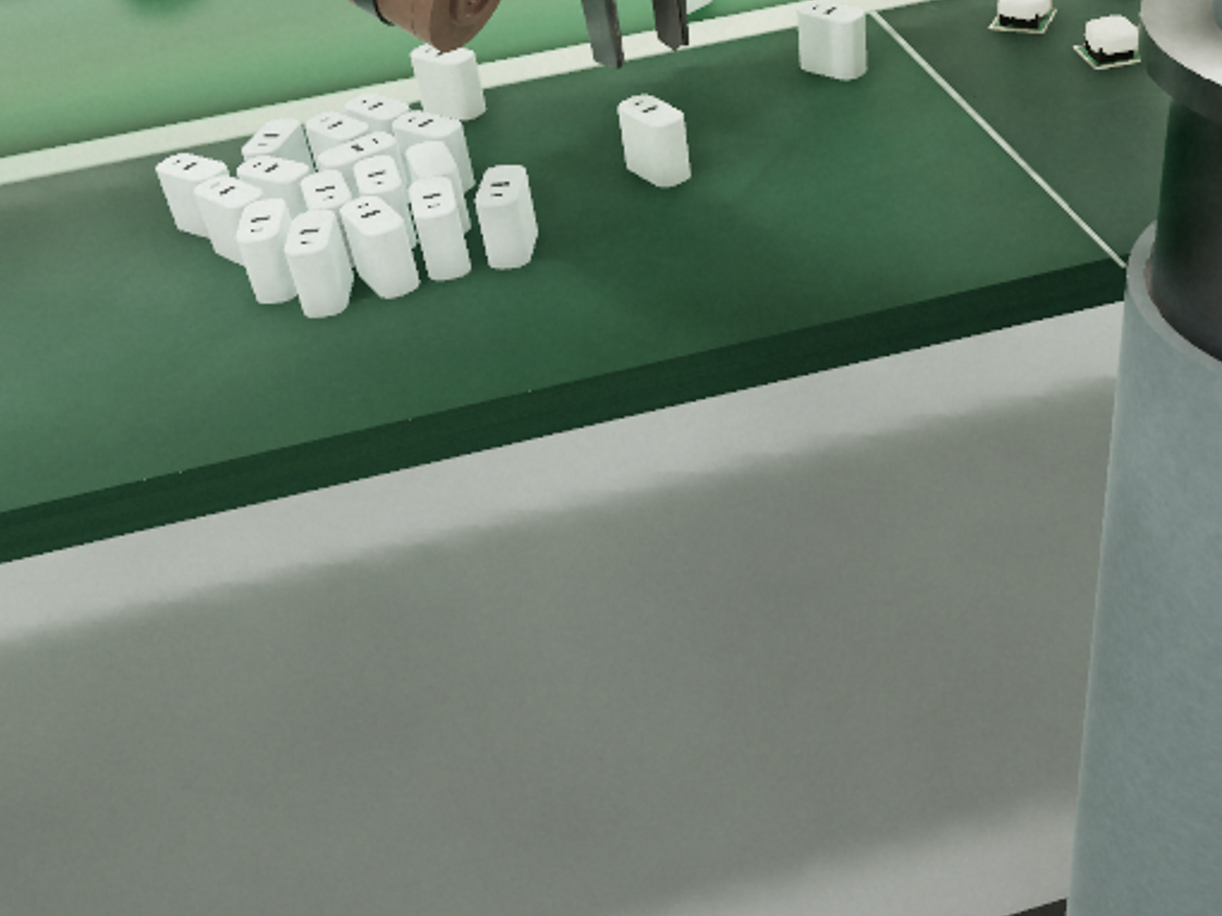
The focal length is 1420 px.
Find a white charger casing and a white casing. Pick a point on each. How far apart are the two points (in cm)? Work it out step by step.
White charger casing: pixel (649, 144), depth ≈ 84.8 cm
White casing: pixel (441, 252), depth ≈ 78.8 cm
Difference in the image plane ≈ 13.4 cm
Depth difference = 84.8 - 78.8 = 6.0 cm
Total distance = sqrt(difference in the image plane^2 + depth difference^2) = sqrt(13.4^2 + 6.0^2) = 14.7 cm
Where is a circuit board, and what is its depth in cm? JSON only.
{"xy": [1034, 8], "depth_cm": 97.3}
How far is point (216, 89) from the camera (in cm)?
104.9
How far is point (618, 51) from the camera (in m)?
0.812
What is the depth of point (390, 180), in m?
0.813
